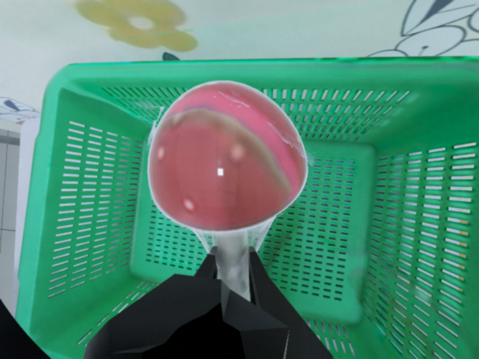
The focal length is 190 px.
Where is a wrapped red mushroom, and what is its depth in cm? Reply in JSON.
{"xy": [233, 188], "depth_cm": 7.7}
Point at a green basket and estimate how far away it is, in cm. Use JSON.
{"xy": [105, 88], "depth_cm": 17.1}
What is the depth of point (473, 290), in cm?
11.1
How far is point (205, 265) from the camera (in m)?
0.10
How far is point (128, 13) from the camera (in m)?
0.12
